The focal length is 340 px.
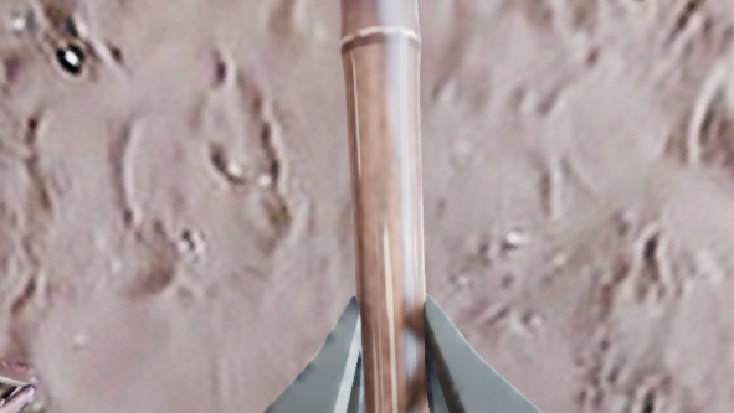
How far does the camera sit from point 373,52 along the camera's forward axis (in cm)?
8.6

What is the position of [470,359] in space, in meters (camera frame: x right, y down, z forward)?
(0.021, 0.031, 0.071)

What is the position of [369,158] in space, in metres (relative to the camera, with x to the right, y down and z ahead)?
(0.001, -0.013, 0.090)

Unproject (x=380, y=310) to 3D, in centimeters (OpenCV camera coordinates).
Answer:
(0.4, 2.8, 9.4)

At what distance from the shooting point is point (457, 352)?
73mm

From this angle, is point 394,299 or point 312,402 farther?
point 394,299

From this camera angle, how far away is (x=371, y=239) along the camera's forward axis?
3.63 inches

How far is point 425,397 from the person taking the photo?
3.95 inches

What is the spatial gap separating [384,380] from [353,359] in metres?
0.021

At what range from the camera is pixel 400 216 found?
91 millimetres

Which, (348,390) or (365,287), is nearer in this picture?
(348,390)

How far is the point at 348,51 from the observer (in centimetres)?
8.9

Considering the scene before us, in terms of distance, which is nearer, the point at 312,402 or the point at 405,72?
the point at 312,402

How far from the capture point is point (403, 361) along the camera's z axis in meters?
0.095

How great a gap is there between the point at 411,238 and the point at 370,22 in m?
0.056

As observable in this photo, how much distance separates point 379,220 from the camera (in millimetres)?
91

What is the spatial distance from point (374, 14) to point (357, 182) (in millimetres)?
43

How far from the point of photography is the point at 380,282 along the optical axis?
0.093m

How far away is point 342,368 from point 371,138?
0.054 metres

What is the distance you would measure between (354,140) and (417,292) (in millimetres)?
45
